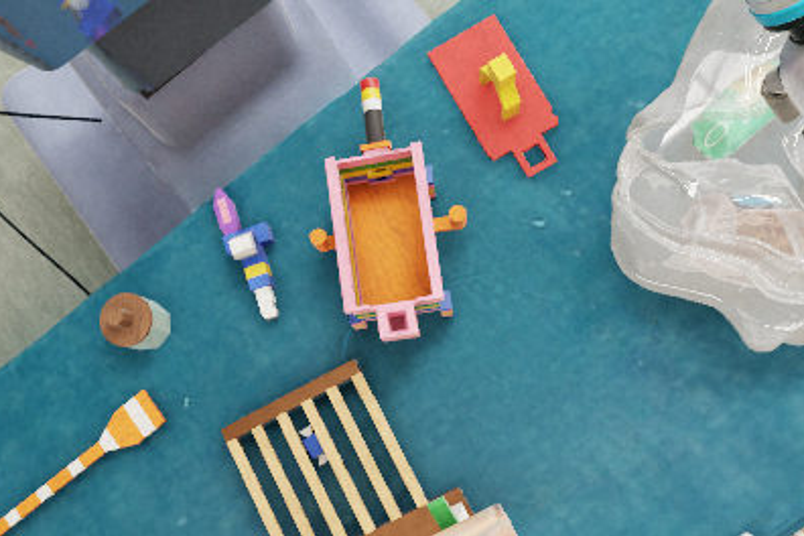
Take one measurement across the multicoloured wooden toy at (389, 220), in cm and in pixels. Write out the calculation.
Physical size ≈ 14.4 cm
Opposite edges: (374, 320), (401, 148)
Size in the image = sqrt((401 - 374)^2 + (320 - 148)^2) = 174 px
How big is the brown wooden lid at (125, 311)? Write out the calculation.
Physical size ≈ 5.1 cm
Opposite edges: (125, 292), (125, 347)
Size in the image = 347 - 292 = 55 px
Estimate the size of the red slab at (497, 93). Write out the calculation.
Physical size ≈ 15.3 cm
Opposite edges: (461, 33), (542, 168)
Size in the image = sqrt((542 - 461)^2 + (168 - 33)^2) = 157 px
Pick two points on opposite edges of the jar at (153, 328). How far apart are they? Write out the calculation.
Physical size ≈ 4.3 cm
Opposite edges: (149, 349), (158, 304)
Size in the image = sqrt((158 - 149)^2 + (349 - 304)^2) = 46 px
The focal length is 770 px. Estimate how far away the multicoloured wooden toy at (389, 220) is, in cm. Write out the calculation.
Distance from the camera = focal length * physical size / size in the image = 770 * 14.4 / 174 = 63.7 cm
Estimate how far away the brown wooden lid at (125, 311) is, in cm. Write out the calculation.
Distance from the camera = focal length * physical size / size in the image = 770 * 5.1 / 55 = 71.4 cm
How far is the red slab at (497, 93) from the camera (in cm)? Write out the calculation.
Distance from the camera = focal length * physical size / size in the image = 770 * 15.3 / 157 = 75.0 cm
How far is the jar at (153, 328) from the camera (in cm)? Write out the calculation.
Distance from the camera = focal length * physical size / size in the image = 770 * 4.3 / 46 = 72.0 cm
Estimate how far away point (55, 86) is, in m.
1.26
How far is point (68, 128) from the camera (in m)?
1.24
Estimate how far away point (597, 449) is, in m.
0.68
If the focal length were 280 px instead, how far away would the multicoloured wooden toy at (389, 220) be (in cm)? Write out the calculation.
Distance from the camera = focal length * physical size / size in the image = 280 * 14.4 / 174 = 23.2 cm
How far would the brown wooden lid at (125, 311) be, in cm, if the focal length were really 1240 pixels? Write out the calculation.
Distance from the camera = focal length * physical size / size in the image = 1240 * 5.1 / 55 = 115.0 cm
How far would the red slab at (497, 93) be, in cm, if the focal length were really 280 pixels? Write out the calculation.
Distance from the camera = focal length * physical size / size in the image = 280 * 15.3 / 157 = 27.3 cm
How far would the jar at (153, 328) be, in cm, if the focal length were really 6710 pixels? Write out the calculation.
Distance from the camera = focal length * physical size / size in the image = 6710 * 4.3 / 46 = 627.2 cm
